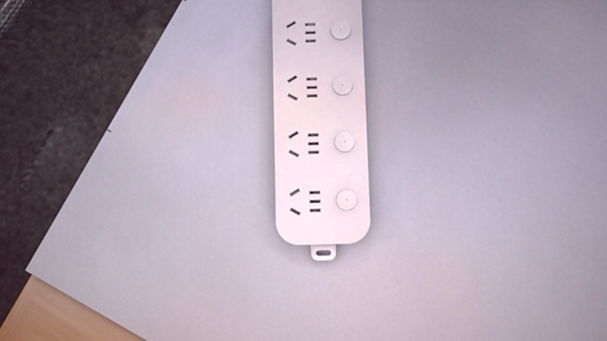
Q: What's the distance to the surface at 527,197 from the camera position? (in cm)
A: 38.2 cm.
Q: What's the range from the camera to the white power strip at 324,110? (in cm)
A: 36.4 cm.
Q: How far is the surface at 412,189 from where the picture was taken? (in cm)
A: 38.6 cm.
